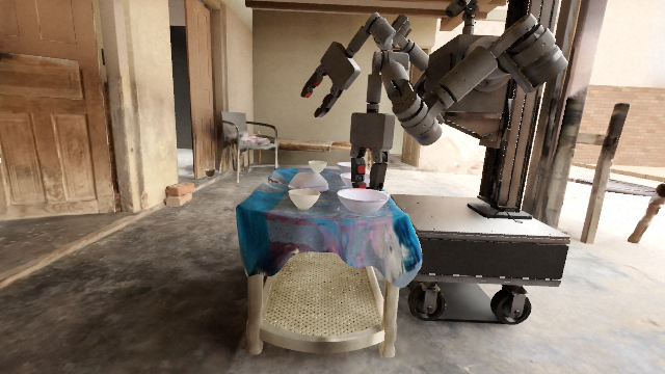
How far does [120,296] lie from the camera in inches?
48.31

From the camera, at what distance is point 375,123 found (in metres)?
0.97

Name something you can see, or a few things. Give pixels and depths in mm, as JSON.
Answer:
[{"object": "cream container", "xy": [297, 196], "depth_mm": 874}, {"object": "brick", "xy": [181, 186], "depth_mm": 2504}]

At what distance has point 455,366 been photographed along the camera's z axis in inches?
38.06

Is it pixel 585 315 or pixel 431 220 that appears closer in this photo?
pixel 431 220

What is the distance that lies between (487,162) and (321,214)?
2.672 feet

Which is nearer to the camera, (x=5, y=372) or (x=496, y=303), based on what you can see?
(x=5, y=372)

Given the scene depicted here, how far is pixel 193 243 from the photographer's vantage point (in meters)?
1.77

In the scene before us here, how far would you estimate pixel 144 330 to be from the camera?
104.5 centimetres

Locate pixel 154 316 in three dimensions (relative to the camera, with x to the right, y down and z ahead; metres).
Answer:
(-0.664, 0.482, 1.122)

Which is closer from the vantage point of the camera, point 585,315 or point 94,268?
point 585,315

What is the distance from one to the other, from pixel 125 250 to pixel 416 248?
61.64 inches

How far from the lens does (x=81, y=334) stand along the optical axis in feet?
3.32

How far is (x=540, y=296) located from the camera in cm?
140.7

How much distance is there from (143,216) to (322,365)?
1.84m

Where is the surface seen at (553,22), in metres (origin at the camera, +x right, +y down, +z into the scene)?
(0.780, -0.582, 1.064)

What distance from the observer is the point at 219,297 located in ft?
4.14

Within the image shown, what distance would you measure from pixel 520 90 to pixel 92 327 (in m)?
1.72
